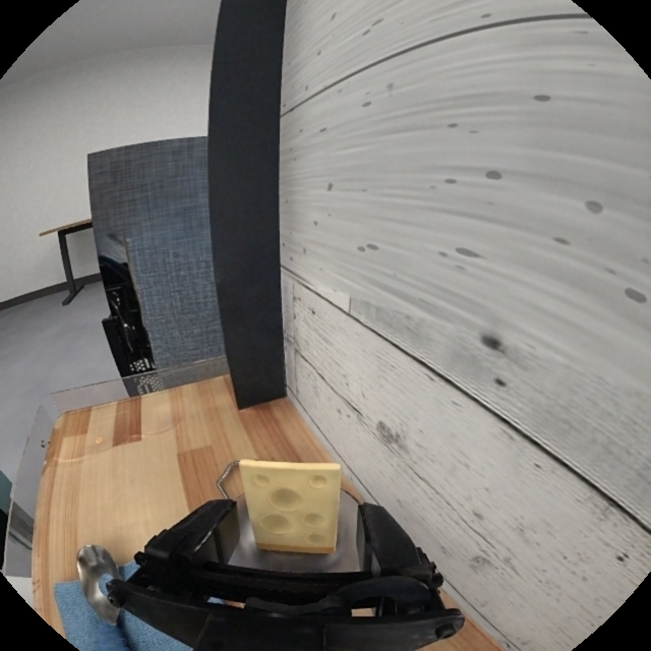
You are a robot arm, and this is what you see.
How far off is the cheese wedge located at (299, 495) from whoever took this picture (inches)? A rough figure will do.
~4 in
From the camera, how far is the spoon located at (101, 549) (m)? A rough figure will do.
~0.08 m
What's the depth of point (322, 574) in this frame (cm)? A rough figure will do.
~6 cm
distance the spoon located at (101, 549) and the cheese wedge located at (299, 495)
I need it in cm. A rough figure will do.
~13 cm
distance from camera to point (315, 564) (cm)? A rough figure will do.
~10 cm
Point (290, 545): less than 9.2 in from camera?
yep
